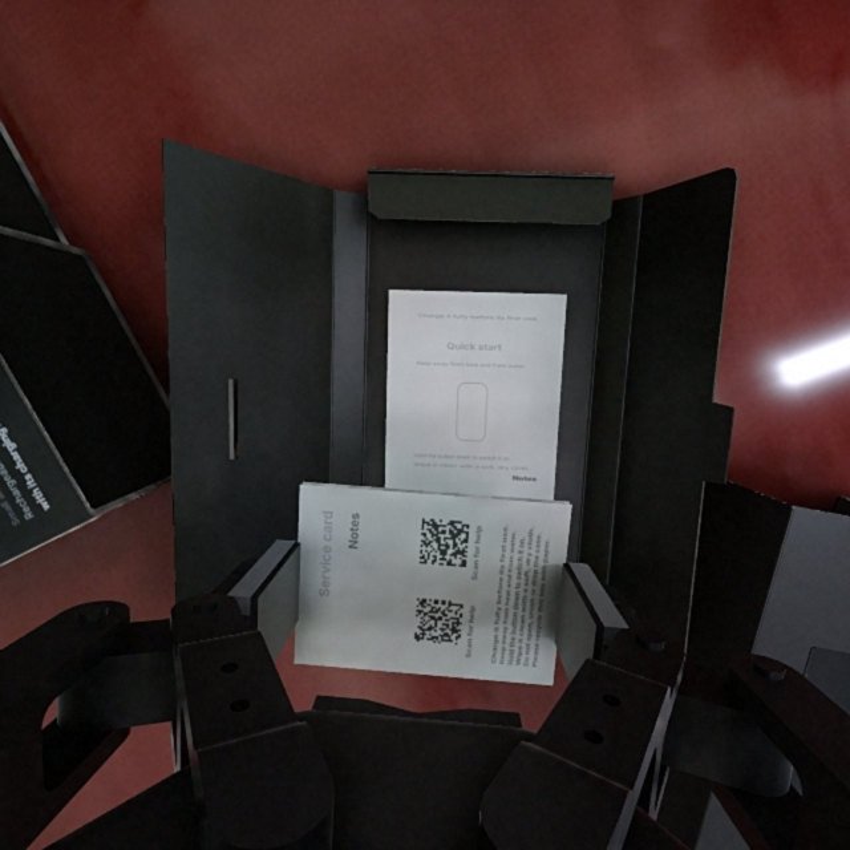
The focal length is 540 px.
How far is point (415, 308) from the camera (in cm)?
21.7
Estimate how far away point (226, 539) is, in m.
0.192
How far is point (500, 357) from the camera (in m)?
0.218
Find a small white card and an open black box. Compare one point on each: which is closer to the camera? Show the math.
Small white card: at (453, 577), depth ~ 14.3 cm
Open black box: at (638, 384), depth ~ 20.4 cm
Compare the depths: 14.3 < 20.4
Closer to the camera: small white card
